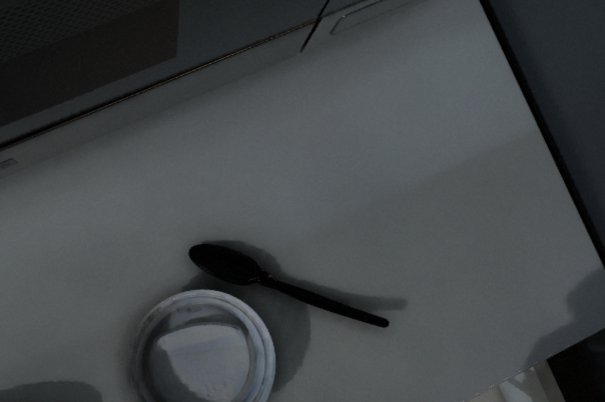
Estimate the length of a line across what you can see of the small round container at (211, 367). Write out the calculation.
Physical size: about 9.3 cm
Edge pixels: (126, 366), (275, 366)
Size in pixels = 275 - 126 = 149 px
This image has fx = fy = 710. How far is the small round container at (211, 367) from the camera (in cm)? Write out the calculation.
Depth = focal length * physical size / size in pixels = 710 * 9.3 / 149 = 44.3 cm
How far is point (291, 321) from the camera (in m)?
0.47
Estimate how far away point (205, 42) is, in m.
0.35
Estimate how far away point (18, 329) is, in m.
0.44
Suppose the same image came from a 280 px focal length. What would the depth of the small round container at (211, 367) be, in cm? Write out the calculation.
Depth = focal length * physical size / size in pixels = 280 * 9.3 / 149 = 17.5 cm
